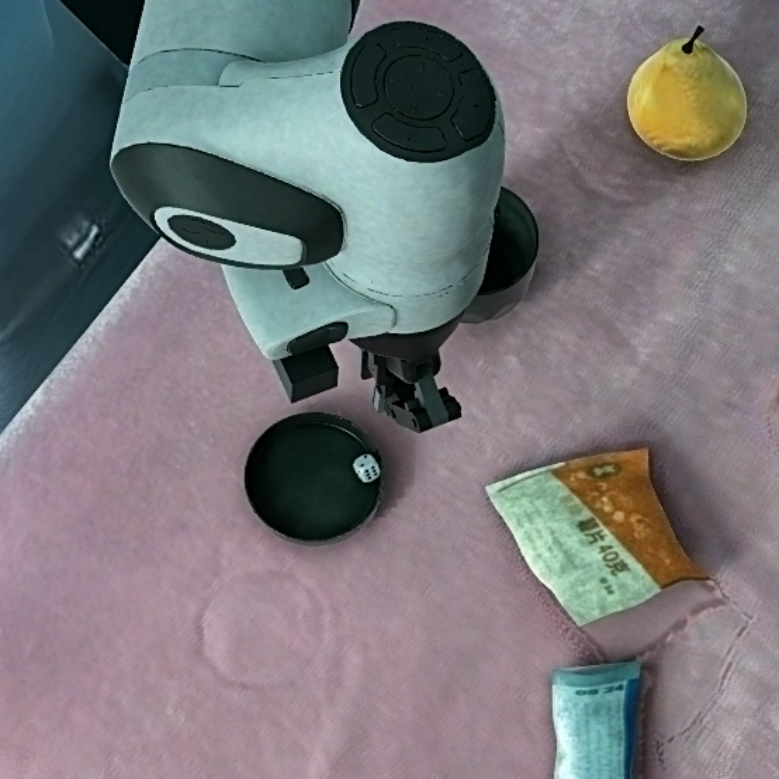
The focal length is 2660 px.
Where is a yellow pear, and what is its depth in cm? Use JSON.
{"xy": [696, 103], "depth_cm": 163.6}
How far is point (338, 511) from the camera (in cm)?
157.7
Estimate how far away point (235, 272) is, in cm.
130.8
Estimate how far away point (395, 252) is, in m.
1.244
